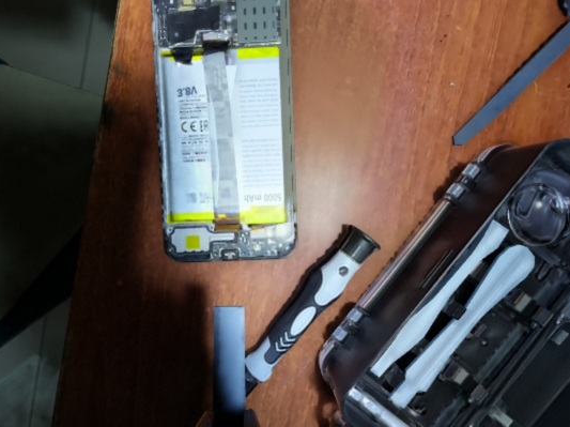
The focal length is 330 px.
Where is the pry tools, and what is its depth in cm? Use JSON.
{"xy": [426, 362], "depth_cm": 14.7}
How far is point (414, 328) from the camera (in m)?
0.144
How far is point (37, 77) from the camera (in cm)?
40.9
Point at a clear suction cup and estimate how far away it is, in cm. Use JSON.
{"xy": [539, 200], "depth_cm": 14.7}
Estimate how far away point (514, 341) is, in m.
0.159
